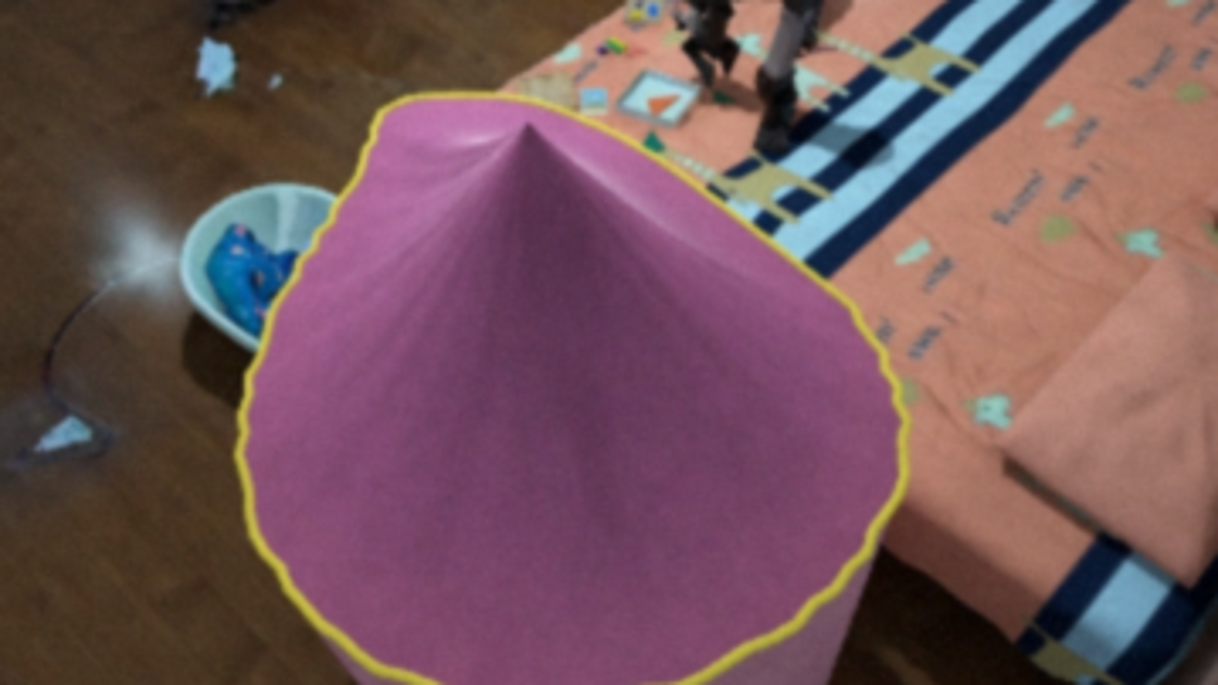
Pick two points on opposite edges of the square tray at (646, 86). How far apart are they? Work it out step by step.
True span ≈ 17.2 cm
Edges: (626, 88), (688, 108)
Span in pixels = sqrt((688 - 626)^2 + (108 - 88)^2) = 65 px
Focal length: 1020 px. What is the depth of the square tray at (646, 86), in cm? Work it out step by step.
Distance = focal length * true span / span in pixels = 1020 * 17.2 / 65 = 269.9 cm
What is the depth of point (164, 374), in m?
2.775
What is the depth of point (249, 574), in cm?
244.8
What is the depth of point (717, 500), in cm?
141.1
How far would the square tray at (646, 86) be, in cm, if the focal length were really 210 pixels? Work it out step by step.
Distance = focal length * true span / span in pixels = 210 * 17.2 / 65 = 55.6 cm
